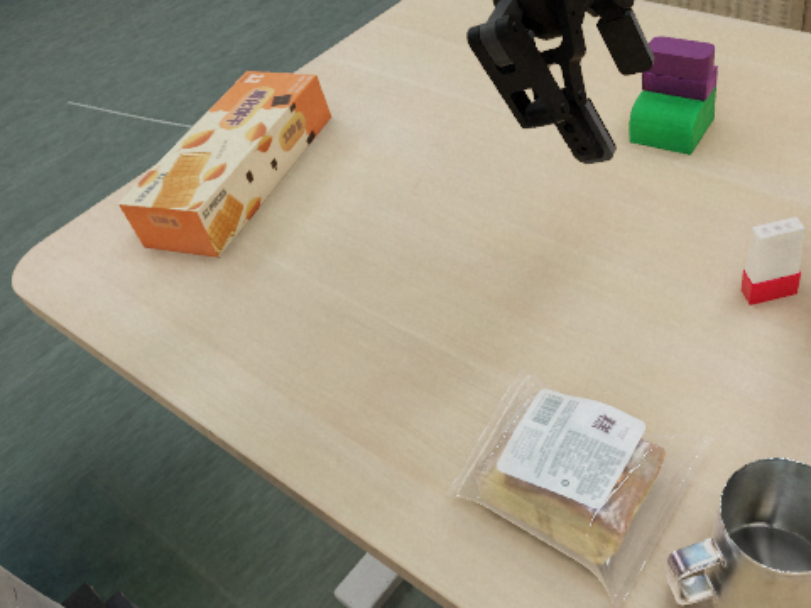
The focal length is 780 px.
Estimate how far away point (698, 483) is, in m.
0.493
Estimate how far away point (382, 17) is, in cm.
99.9
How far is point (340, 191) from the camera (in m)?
0.754
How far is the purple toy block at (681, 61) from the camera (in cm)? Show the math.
True size ≈ 5.0 cm
Edges: (676, 95), (686, 38)
Size in pixels = sqrt((686 - 676)^2 + (95 - 38)^2) = 58 px
Depth = focal length * true size / size in pixels = 780 * 5.0 / 58 = 67.2 cm
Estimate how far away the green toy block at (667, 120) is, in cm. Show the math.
True size ≈ 8.2 cm
Edges: (628, 120), (712, 120)
Size in pixels = 712 - 628 = 84 px
Depth = focal length * true size / size in pixels = 780 * 8.2 / 84 = 76.1 cm
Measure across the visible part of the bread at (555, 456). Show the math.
True size ≈ 13.3 cm
Edges: (490, 418), (667, 523)
Size in pixels = sqrt((667 - 490)^2 + (523 - 418)^2) = 206 px
